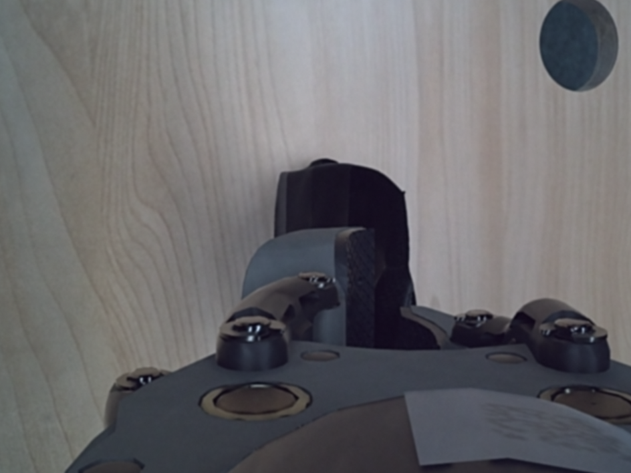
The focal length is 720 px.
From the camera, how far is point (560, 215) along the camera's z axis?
0.378 meters

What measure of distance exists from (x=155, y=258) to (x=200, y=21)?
10.6 cm

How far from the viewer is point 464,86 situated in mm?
354

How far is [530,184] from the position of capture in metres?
0.370

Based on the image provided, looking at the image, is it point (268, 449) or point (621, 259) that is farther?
point (621, 259)

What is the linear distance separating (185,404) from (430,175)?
286mm

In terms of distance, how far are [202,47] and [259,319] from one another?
24.2cm

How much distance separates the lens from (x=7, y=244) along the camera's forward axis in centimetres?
30.3

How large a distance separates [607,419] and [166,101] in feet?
0.882

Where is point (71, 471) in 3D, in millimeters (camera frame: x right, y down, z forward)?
(-22, 21, 65)

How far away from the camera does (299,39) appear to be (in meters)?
0.328

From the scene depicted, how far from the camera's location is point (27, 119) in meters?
0.300

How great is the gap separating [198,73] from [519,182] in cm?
17.1

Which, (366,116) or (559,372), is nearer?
(559,372)

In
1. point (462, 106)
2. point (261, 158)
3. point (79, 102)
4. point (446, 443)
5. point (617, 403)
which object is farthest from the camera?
point (462, 106)

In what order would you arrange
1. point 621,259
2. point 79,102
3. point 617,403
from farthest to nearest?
point 621,259 > point 79,102 > point 617,403

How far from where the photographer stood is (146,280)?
32.0 centimetres

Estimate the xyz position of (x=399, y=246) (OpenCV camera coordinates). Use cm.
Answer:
(2.2, 0.3, 18.9)

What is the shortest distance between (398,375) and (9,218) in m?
0.253

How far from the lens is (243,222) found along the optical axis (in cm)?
33.0

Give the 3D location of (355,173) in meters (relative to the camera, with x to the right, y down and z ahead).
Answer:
(0.012, -0.019, 0.213)

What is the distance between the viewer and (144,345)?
323 mm
